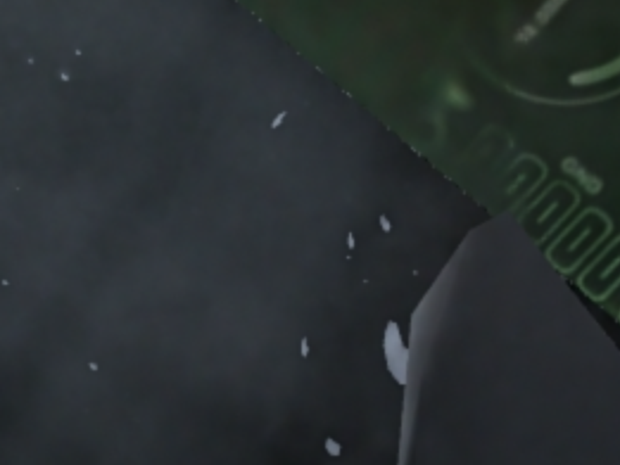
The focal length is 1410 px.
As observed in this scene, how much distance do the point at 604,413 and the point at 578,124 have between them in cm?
11.9

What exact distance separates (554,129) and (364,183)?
0.025 m

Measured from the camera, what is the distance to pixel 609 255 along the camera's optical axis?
179 mm

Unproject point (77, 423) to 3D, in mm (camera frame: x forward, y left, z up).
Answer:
(196, 32, -27)

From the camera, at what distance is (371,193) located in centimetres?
18.3

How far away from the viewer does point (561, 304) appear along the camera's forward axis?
6.7 cm

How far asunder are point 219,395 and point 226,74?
4.4 cm

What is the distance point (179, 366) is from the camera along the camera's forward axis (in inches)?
7.56

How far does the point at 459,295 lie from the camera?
69 mm

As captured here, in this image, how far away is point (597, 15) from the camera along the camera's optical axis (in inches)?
6.79

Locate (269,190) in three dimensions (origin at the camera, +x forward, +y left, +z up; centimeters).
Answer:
(18.5, 0.5, 0.5)

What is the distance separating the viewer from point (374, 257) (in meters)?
0.185

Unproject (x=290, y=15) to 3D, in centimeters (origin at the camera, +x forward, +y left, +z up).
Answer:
(17.7, 0.2, 2.7)

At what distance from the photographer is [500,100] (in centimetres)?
17.6

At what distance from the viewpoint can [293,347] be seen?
0.190 meters
